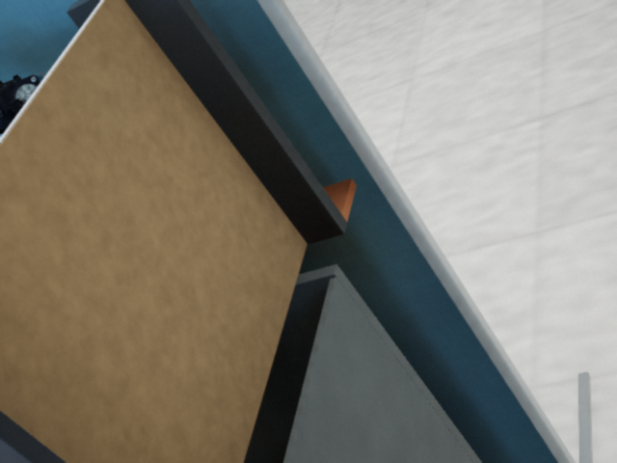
Operator: Order the point at (19, 54) and the point at (191, 434) by distance to the camera: which is closest?
Options: the point at (19, 54) | the point at (191, 434)
Robot: the point at (191, 434)
Operator: Tell me the distance between the point at (92, 266) and the point at (400, 412).
Options: 0.09 m | 0.18 m | 0.33 m
Robot: 0.33 m
Operator: Please estimate how far the point at (430, 447) lies from the point at (210, 383).
Options: 0.56 m | 0.06 m | 0.27 m | 0.13 m
Robot: 0.27 m
Operator: Determine whether the point at (400, 412) or the point at (210, 383) is closer to the camera.
Options: the point at (400, 412) | the point at (210, 383)
Robot: the point at (210, 383)
Operator: Give the depth of the point at (161, 93) relative to the camera.
Options: 0.65 m | 0.42 m
Robot: 0.65 m
Operator: How much distance separates the camera from the point at (92, 266)?
Options: 0.54 m | 0.34 m
Robot: 0.54 m
Operator: What's the z-distance of the point at (430, 447) from the camera?
Options: 3.18 m | 0.80 m | 2.01 m | 1.27 m
Robot: 0.80 m
